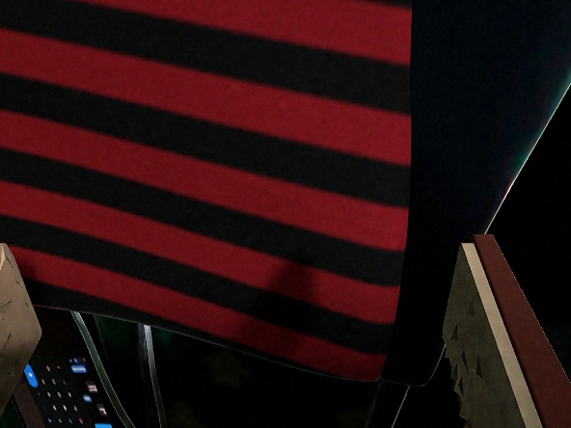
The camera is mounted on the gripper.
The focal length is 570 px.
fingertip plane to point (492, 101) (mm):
55
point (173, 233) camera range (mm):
183
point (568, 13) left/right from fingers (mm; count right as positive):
70
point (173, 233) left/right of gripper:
left
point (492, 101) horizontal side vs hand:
right
